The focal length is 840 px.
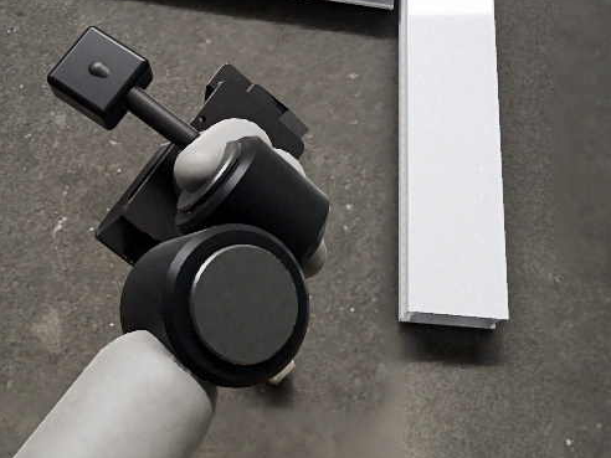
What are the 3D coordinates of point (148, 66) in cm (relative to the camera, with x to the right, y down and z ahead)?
(-8.5, -8.8, 45.0)

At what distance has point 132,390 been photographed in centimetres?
30.2

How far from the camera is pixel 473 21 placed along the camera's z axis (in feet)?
2.651

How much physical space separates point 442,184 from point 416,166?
2.7 cm

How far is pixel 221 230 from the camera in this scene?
0.323 metres

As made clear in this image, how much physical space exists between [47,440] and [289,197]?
14.3 cm

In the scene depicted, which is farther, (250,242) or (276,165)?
(276,165)

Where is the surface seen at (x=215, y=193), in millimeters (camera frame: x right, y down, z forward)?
(-39, -16, 361)

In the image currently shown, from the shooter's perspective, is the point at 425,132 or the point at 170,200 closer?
the point at 170,200

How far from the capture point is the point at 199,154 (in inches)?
14.54

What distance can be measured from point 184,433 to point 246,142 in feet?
0.446

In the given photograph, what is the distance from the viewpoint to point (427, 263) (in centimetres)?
71.3

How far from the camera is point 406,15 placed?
805mm

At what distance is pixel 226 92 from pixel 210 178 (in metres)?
0.133

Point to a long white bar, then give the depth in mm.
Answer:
(431,196), 735 mm

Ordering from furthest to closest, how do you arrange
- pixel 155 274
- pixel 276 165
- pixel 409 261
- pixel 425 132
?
pixel 425 132 → pixel 409 261 → pixel 276 165 → pixel 155 274

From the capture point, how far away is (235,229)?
1.070ft

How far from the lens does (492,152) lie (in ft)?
2.494
